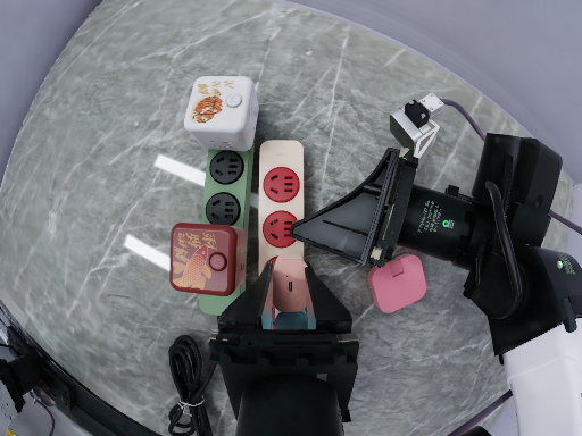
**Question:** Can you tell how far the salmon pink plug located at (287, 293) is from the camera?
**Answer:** It's about 8 inches away.

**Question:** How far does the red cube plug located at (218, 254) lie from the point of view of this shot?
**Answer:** Around 7 inches.

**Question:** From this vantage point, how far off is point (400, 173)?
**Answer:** Looks like 7 inches.

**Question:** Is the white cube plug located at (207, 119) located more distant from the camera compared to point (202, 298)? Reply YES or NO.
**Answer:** NO

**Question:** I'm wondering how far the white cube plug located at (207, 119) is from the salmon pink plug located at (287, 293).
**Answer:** About 6 inches, straight-line.

